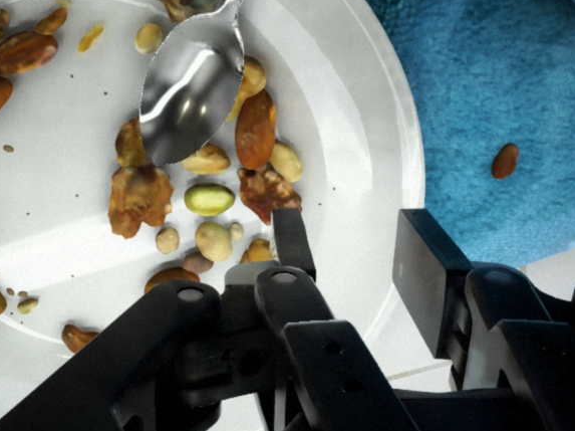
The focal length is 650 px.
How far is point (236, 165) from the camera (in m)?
0.212
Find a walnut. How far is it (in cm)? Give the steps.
Location: (130, 203)
Opposite edges: (109, 206), (173, 192)
Size in the image = √((173 − 109)² + (206 − 192)²) = 66 px
True size ≈ 2.1 cm
Distance from the camera = focal length × true size / size in the image = 650 × 2.1 / 66 = 20.7 cm
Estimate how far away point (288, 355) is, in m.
0.099
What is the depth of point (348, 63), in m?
0.186
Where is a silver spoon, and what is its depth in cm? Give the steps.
Location: (200, 76)
Opposite edges: (155, 53), (241, 79)
Size in the image = √((241 − 155)² + (79 − 53)²) = 90 px
True size ≈ 2.6 cm
Distance from the camera = focal length × true size / size in the image = 650 × 2.6 / 90 = 18.8 cm
